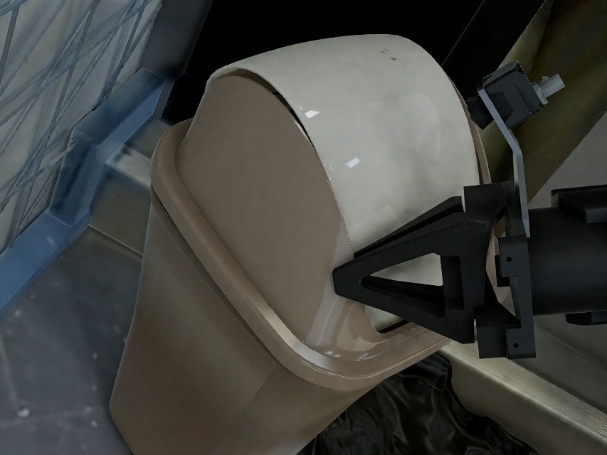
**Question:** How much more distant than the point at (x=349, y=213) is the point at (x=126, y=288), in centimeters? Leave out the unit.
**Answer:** 34.4

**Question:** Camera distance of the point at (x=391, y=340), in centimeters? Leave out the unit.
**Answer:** 50.6

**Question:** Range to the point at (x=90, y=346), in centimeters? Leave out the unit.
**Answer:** 76.0

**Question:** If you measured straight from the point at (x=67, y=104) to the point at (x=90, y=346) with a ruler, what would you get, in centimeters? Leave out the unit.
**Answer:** 21.2

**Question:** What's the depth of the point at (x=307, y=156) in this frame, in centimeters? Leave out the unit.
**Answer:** 46.6

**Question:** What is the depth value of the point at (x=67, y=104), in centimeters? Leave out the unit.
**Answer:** 70.1

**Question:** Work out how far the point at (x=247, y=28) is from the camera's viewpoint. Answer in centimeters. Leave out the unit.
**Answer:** 79.0

